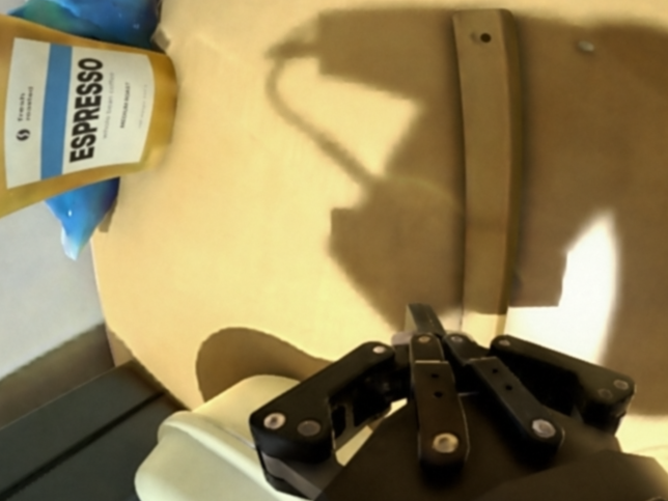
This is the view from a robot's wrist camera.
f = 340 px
### Which way and how far, horizontally and vertically, to line the fingers up with the point at x=397, y=1? Tell me briefly.
Approximately 0.8cm to the left and 17.5cm up.

### How far do the arm's fingertips sit from the point at x=161, y=221? Tell me briefly.
25.5cm.

### For this image, determine the depth of the point at x=397, y=1. Tell me briefly.
About 13.7cm.

